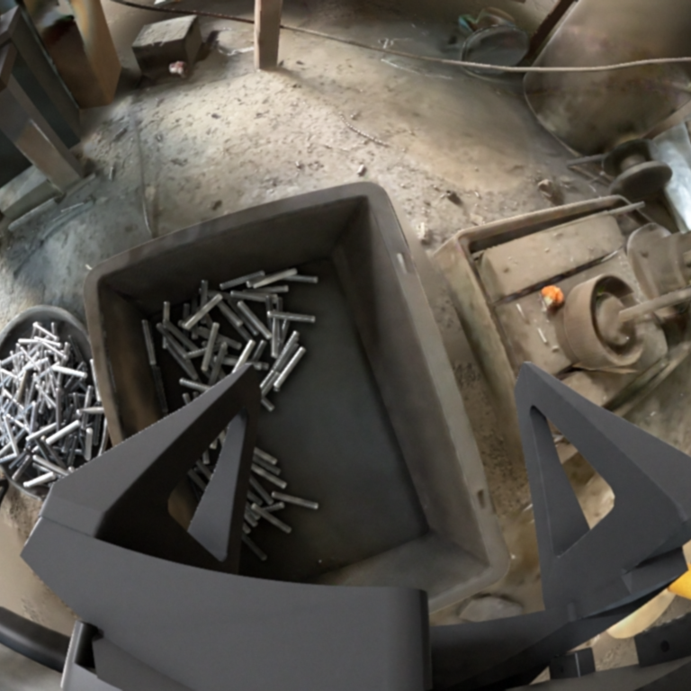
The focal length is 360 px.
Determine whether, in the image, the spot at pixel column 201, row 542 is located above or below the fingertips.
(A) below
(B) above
A
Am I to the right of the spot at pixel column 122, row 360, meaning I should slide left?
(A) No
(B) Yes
B
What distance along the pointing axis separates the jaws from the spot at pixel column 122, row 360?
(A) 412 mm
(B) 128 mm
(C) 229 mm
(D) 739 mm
B
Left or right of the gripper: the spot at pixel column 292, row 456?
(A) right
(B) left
B
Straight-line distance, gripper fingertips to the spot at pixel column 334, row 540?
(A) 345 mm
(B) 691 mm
A
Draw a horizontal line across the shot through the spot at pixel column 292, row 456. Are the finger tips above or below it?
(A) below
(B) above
B
